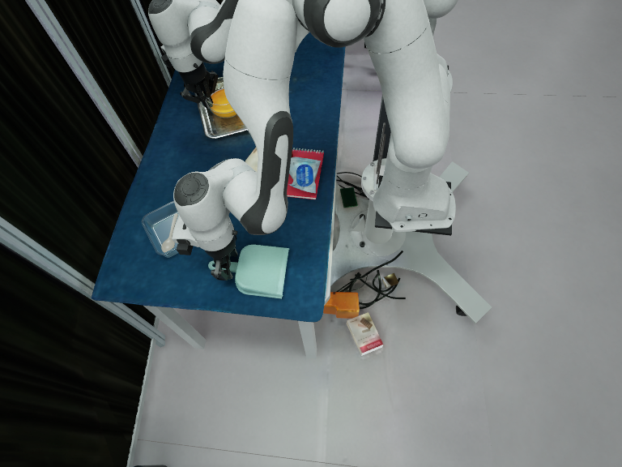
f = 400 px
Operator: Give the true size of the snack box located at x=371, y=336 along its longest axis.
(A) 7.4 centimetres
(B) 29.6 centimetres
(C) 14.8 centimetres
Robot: (C)
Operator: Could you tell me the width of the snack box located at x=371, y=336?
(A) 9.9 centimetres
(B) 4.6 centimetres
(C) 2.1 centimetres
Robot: (A)
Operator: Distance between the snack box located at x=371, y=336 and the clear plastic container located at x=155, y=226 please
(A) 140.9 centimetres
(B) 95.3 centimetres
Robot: (B)
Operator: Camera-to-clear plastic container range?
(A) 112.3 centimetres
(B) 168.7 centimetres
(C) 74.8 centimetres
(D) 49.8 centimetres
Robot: (A)
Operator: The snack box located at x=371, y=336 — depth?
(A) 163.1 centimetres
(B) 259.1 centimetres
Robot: (A)
